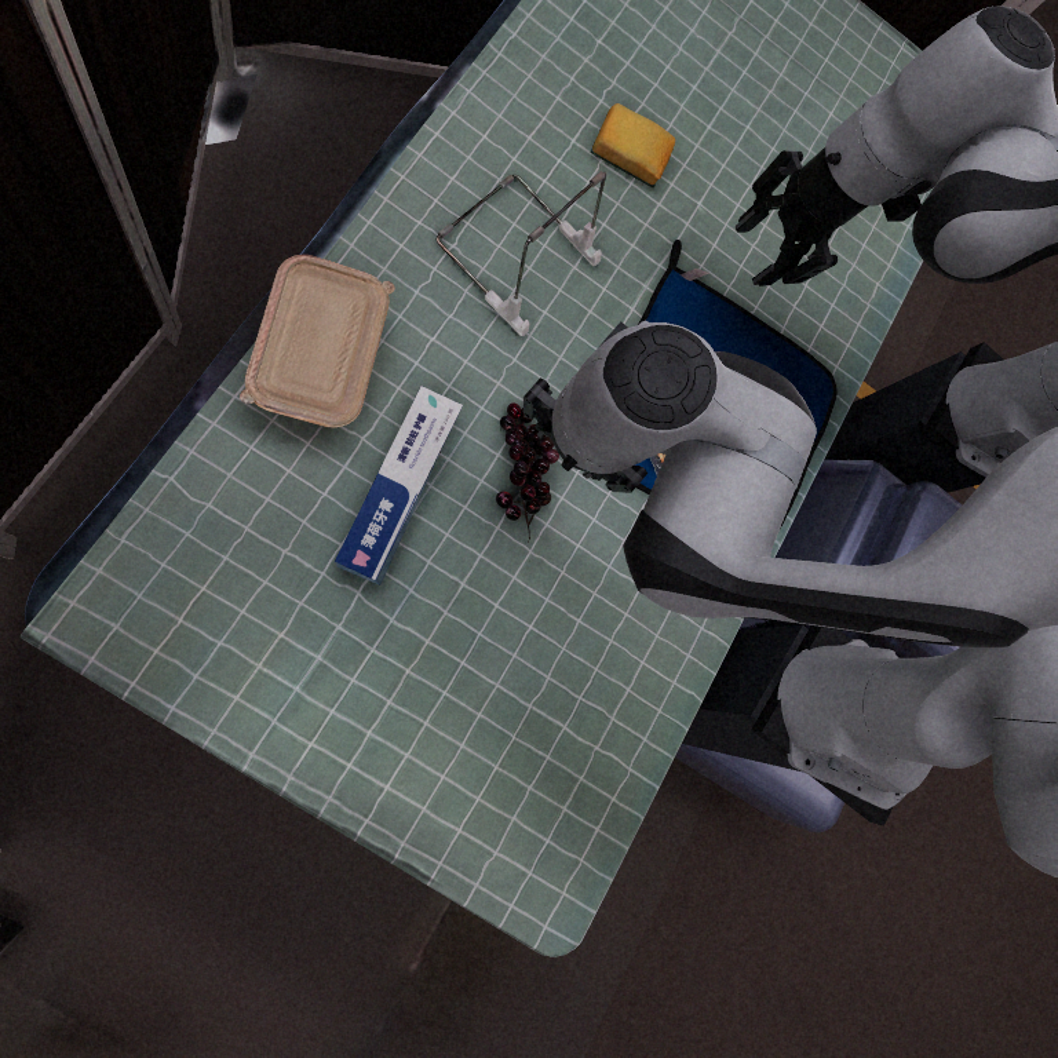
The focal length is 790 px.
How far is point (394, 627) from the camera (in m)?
0.899
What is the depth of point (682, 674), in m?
0.980
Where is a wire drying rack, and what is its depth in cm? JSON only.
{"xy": [511, 312], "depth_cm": 96.5}
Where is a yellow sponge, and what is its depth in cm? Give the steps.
Pixel: (649, 149)
Opposite edges: (600, 127), (668, 162)
Span in the image = √((668 - 600)² + (162 - 127)²) = 76 px
Actual span ≈ 10.1 cm
Depth = focal length · actual span / span in the image = 790 · 10.1 / 76 = 105.0 cm
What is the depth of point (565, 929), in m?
0.896
